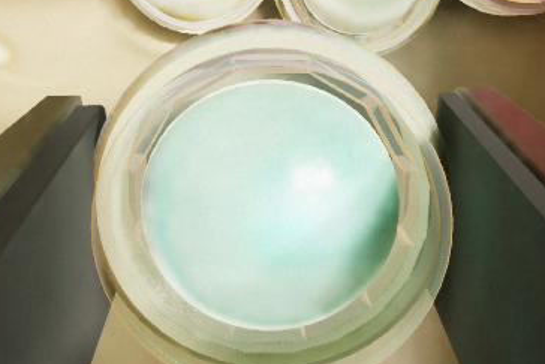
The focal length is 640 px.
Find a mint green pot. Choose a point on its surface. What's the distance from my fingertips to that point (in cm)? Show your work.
Where the fingertips would meet: at (268, 188), depth ≈ 7.8 cm
Mint green pot: at (334, 219), depth ≈ 6.2 cm
Forward = object depth − fingertip depth = 6.2 − 7.8 = -1.6 cm
Right of the fingertips ≈ 0.6 cm
Down from the fingertips ≈ 0.2 cm
Total distance = √(forward² + right² + down²) = √((-1.6)² + 0.6² + 0.2²) = 1.7 cm
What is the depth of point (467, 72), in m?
0.16
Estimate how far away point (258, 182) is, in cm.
6.1
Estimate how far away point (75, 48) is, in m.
0.16
